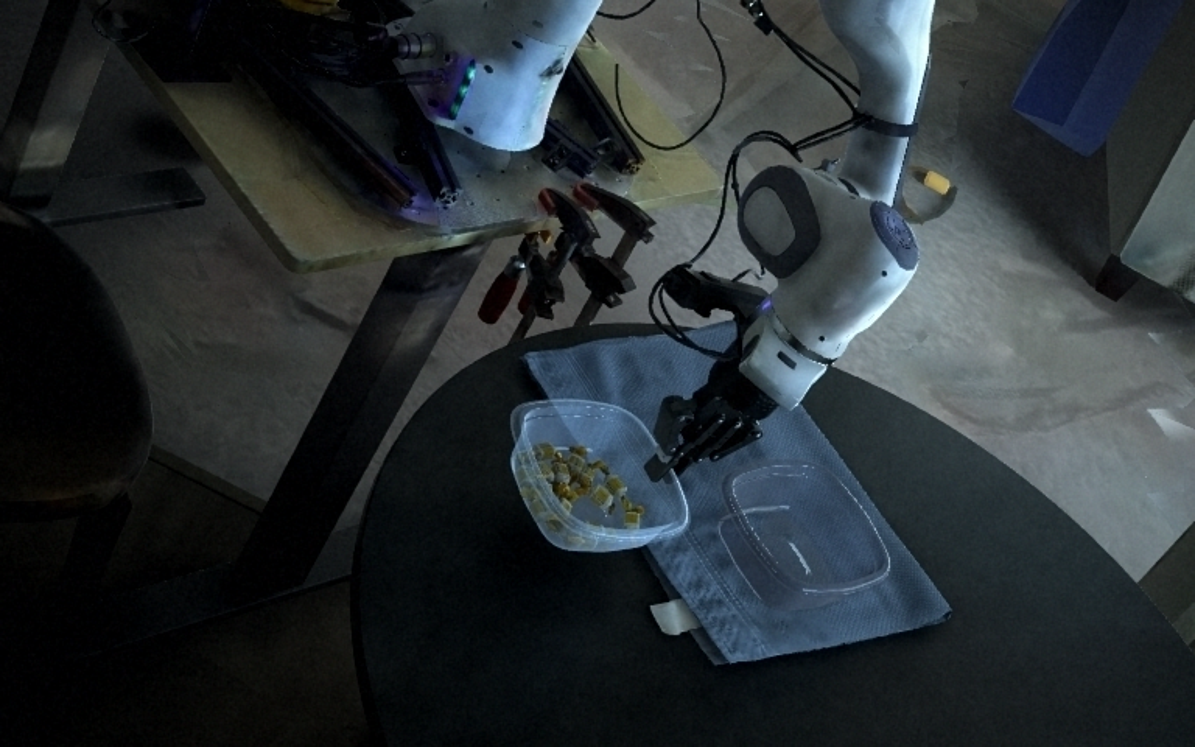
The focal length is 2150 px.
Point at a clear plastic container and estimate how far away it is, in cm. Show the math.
Pixel: (567, 424)
Endpoints: (577, 398), (615, 550)
Apparent span = √((615 − 577)² + (550 − 398)²) = 157 px
Physical span ≈ 16.1 cm
Distance from the camera = focal length × physical span ÷ apparent span = 2150 × 16.1 ÷ 157 = 220.5 cm
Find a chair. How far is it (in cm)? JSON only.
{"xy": [61, 374], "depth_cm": 235.2}
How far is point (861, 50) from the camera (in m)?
2.01
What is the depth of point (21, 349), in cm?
235.1
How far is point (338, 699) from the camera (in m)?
2.83
